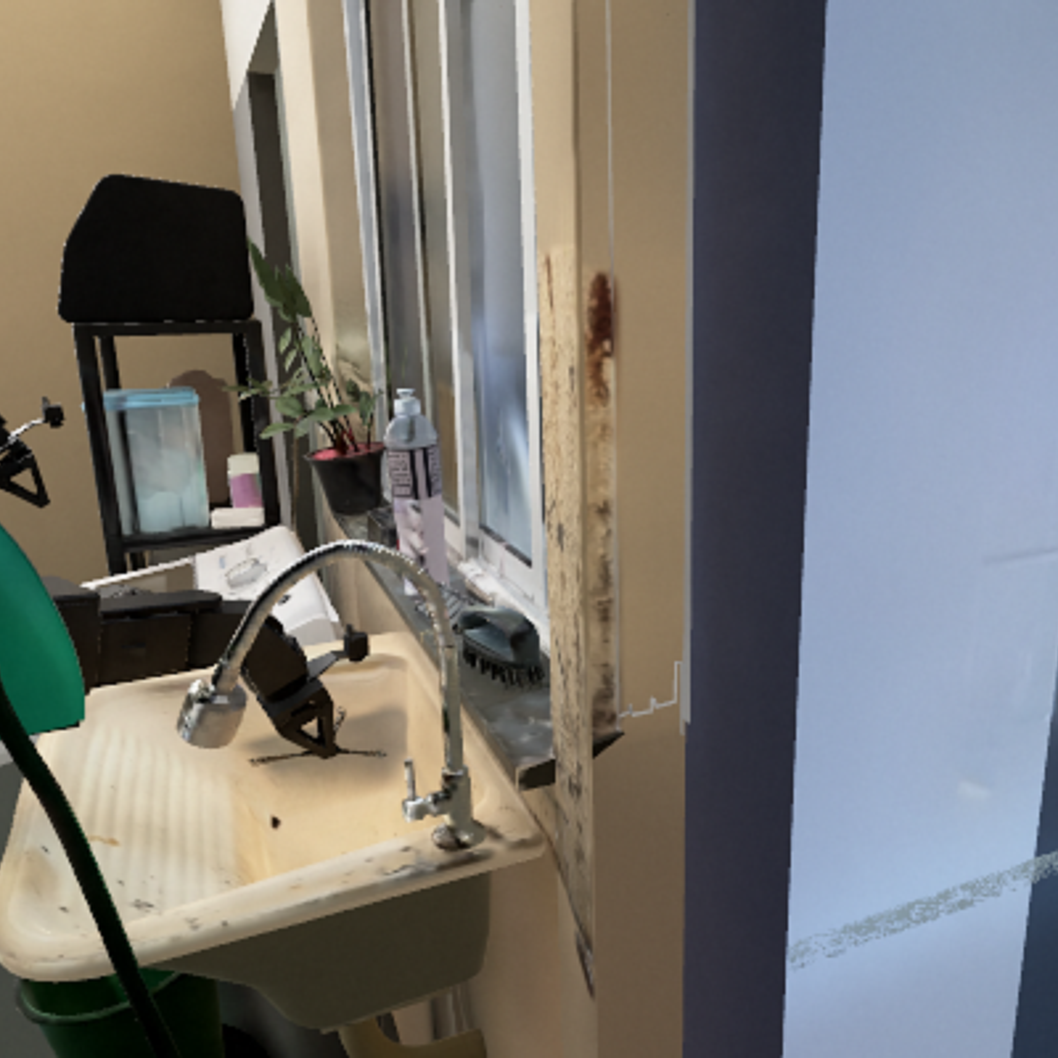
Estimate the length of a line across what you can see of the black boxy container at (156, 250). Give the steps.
True size ≈ 24.7 cm
Opposite edges: (156, 180), (156, 322)
Apparent size = 322 − 180 = 142 px
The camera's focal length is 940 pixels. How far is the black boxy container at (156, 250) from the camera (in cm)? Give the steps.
Distance = focal length × true size / apparent size = 940 × 24.7 / 142 = 163.5 cm
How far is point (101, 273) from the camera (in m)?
1.657
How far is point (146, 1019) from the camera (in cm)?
68.9
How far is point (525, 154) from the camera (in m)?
0.973
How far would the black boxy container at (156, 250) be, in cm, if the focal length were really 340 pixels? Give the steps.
Distance = focal length × true size / apparent size = 340 × 24.7 / 142 = 59.1 cm
